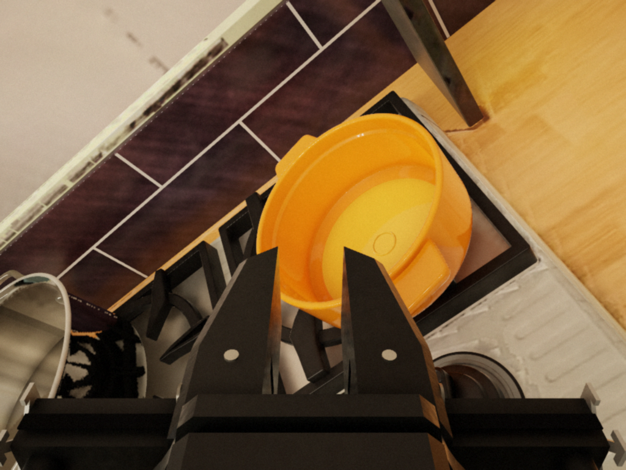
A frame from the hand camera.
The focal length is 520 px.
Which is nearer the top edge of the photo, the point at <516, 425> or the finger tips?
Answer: the finger tips
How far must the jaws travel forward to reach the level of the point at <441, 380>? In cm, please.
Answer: ~3.2 centimeters
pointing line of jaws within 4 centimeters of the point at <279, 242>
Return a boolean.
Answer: false
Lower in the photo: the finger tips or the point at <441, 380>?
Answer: the point at <441, 380>
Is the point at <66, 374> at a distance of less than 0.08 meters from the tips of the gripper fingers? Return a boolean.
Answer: false
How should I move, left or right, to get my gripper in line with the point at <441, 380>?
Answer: right
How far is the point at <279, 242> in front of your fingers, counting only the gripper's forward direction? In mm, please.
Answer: ~101 millimeters
